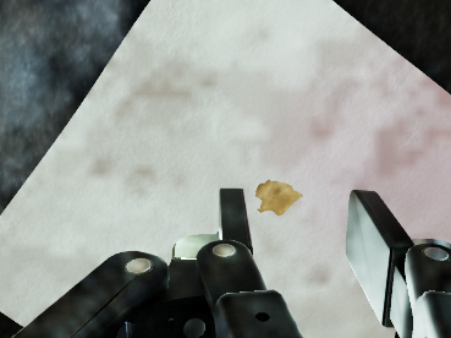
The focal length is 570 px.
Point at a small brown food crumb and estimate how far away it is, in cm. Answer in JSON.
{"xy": [274, 202], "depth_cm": 20.4}
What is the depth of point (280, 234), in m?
0.21
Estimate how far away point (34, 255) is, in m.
0.21
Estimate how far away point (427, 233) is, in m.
0.21
